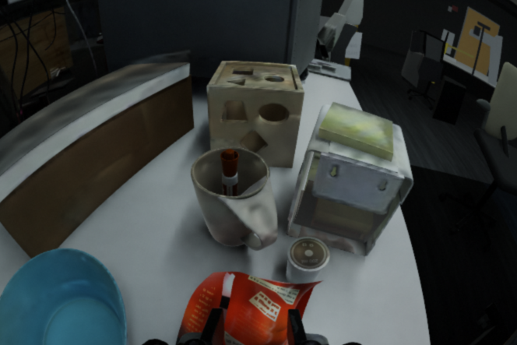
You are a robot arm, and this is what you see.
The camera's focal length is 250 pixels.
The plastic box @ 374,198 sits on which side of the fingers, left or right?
right
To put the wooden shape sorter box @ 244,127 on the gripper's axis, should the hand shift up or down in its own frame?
up
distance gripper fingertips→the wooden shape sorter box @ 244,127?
about 29.2 cm
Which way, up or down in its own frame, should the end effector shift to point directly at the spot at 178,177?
up
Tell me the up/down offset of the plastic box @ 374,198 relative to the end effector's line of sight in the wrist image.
7.4 cm up
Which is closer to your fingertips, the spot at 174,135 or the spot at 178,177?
the spot at 178,177
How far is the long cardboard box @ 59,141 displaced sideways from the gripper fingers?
25.0 cm to the left
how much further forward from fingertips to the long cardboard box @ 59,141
about 9.3 cm
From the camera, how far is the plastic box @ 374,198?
about 24.1 cm
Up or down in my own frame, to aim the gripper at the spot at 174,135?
up
